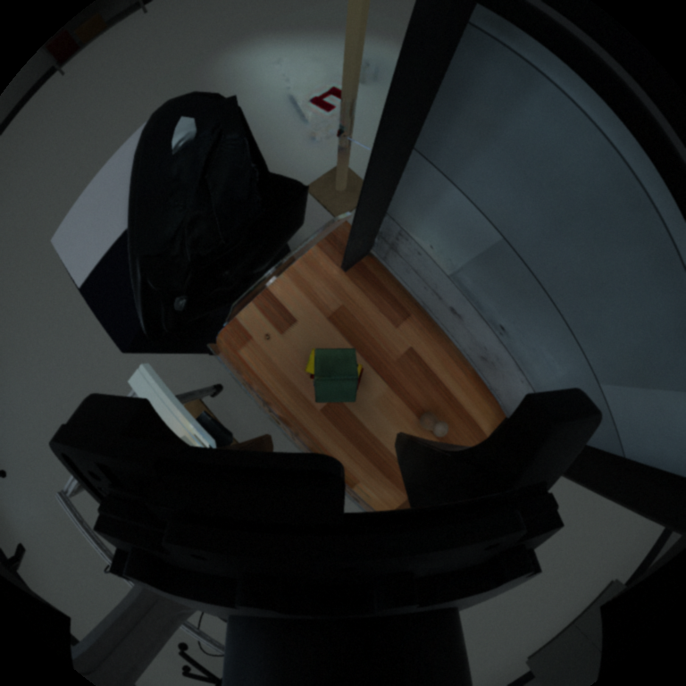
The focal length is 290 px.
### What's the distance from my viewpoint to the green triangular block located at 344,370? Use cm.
19.9 centimeters

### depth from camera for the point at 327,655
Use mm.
27 millimeters

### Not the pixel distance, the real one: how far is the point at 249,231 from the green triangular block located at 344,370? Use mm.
402 millimeters

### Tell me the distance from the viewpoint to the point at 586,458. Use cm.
20.8 centimeters

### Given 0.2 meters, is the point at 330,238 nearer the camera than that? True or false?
false

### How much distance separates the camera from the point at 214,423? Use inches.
15.5 inches

